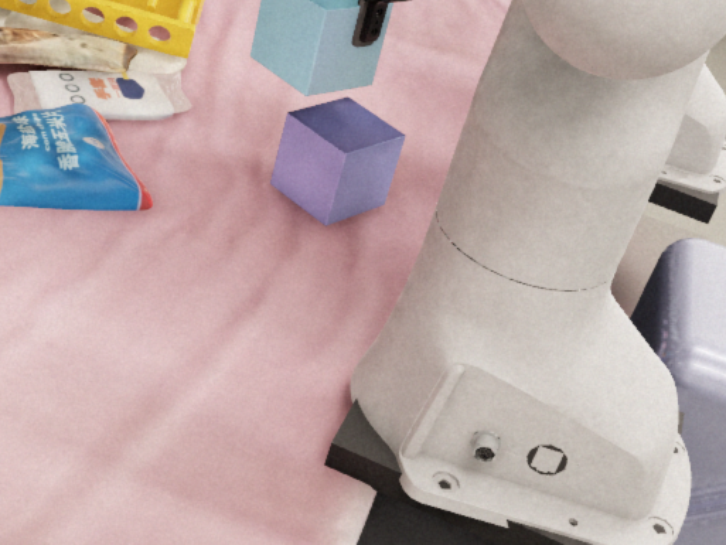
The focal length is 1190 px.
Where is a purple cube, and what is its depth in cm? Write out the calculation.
Location: (319, 142)
Opposite edges: (280, 144), (391, 178)
Apparent size = sqrt((391 - 280)^2 + (178 - 144)^2) = 116 px
Real size: about 9.5 cm
Distance = focal length * real size / apparent size = 1190 * 9.5 / 116 = 97.5 cm
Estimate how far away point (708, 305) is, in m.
0.915
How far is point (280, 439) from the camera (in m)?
0.730
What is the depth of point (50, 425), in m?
0.695
